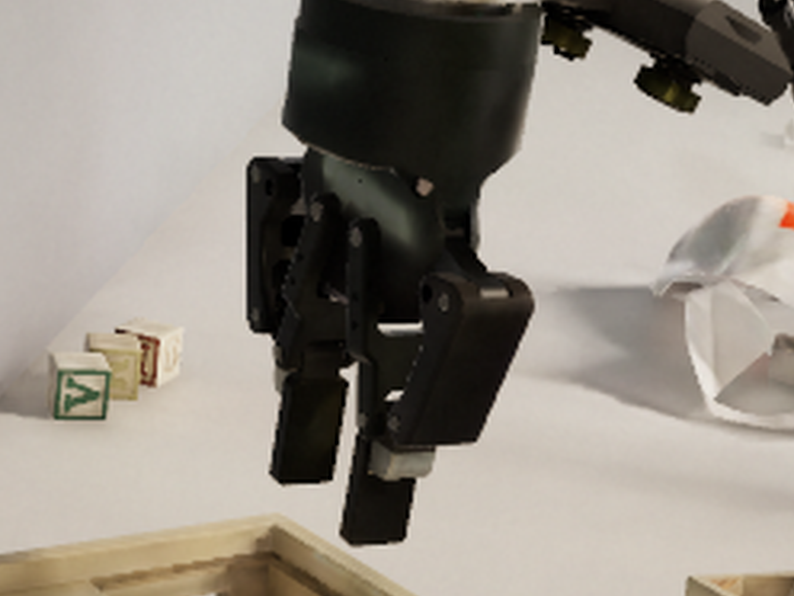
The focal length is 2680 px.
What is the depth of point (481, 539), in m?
1.356
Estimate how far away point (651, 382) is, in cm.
163.1
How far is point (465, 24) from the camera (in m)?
0.787
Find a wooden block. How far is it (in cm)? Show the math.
Pixel: (68, 373)
Opposite edges: (78, 352), (78, 419)
Size in the image = 419 - 352 = 67 px
Actual size ~ 3.7 cm
Distance = focal length * actual size / size in the image = 2680 * 3.7 / 67 = 148.0 cm
